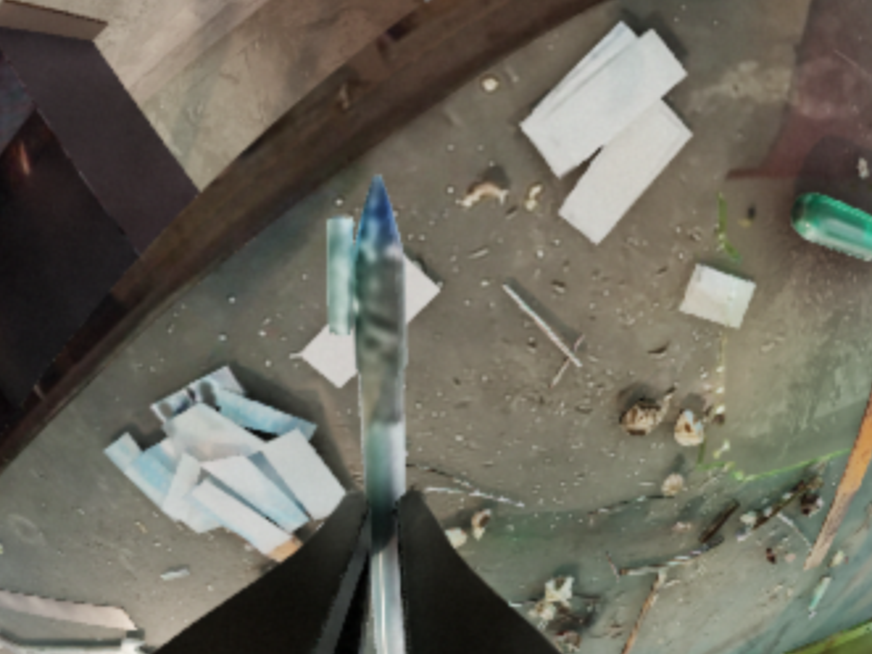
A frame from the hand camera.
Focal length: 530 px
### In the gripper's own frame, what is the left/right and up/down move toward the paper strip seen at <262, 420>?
left 5.5 cm and down 3.1 cm

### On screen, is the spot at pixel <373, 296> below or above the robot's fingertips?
above

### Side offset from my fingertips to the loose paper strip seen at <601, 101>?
right 7.1 cm

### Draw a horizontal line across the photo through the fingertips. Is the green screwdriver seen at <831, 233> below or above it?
above

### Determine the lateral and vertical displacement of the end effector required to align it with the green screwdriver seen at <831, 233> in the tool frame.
right 17.1 cm and up 5.6 cm

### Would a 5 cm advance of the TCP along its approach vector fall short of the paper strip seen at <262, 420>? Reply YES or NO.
YES

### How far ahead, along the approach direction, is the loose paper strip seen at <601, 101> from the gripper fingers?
approximately 8.8 cm

